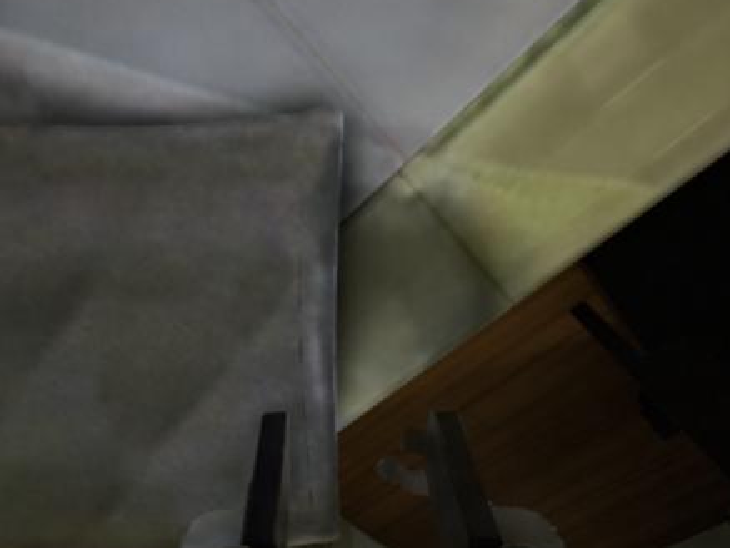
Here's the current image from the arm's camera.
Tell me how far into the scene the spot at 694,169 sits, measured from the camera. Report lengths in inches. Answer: 5.5 in
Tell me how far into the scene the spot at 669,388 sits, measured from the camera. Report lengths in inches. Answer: 13.6 in
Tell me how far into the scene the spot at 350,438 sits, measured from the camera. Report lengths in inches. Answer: 55.6 in
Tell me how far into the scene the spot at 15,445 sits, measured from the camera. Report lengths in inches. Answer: 6.2 in
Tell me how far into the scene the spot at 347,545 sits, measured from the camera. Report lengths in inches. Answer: 58.7 in
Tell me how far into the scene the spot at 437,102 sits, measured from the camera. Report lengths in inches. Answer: 5.3 in
